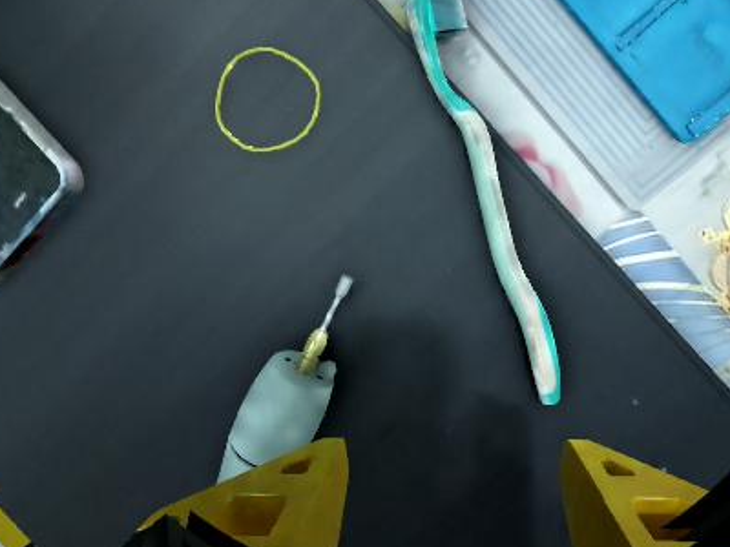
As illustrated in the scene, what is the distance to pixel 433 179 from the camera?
19.5 centimetres

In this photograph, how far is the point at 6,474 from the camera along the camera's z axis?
266 mm

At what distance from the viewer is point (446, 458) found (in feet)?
0.678

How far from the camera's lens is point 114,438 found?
0.248 meters

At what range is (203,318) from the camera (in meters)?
0.229

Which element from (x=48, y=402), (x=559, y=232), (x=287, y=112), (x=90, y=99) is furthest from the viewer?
(x=48, y=402)

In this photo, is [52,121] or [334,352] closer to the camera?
[334,352]

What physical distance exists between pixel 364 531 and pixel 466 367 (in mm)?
94

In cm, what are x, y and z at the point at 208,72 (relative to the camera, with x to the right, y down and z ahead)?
(-6.5, -8.8, 21.6)

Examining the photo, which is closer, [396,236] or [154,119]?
[396,236]

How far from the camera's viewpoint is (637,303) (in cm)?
17.8

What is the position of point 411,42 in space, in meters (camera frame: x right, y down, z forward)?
(0.021, -0.096, 0.192)

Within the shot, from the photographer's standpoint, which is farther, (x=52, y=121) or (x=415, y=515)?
(x=52, y=121)

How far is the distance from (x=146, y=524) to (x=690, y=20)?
9.04 inches

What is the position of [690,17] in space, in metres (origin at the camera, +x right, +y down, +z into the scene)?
(0.128, -0.101, 0.163)

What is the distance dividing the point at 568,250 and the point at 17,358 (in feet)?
0.875

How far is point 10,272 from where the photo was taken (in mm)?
252

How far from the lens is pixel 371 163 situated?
20.2cm

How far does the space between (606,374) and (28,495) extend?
28.9 cm

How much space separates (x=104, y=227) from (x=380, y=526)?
18.9cm

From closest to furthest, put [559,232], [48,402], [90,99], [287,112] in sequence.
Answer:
1. [559,232]
2. [287,112]
3. [90,99]
4. [48,402]

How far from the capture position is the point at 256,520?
0.090m

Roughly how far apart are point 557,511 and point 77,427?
0.765 feet
